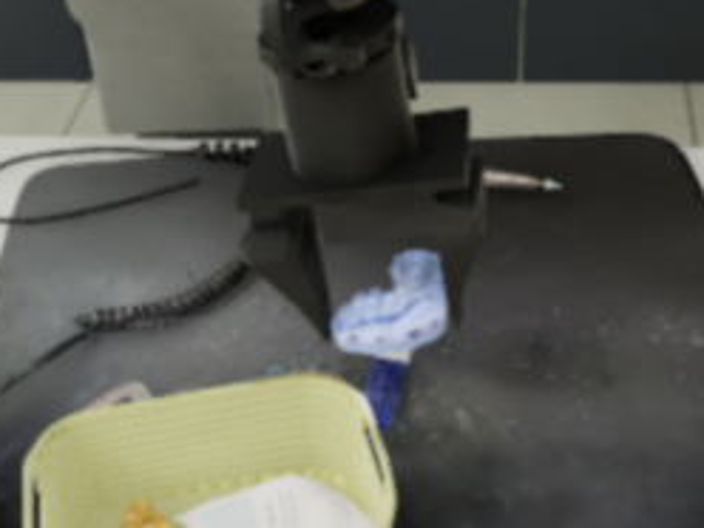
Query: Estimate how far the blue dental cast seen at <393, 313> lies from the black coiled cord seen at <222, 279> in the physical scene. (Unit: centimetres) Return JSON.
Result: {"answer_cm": 23.5}
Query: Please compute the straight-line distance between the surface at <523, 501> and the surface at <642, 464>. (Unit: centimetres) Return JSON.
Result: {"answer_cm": 7.0}
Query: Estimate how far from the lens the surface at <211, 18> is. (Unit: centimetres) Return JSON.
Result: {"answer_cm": 98.8}
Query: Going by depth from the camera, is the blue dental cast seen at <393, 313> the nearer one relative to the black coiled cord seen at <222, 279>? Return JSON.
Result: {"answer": true}
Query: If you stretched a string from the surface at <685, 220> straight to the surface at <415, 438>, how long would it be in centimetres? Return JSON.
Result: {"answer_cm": 26.7}
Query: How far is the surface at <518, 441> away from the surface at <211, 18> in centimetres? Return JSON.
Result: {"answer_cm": 47.3}
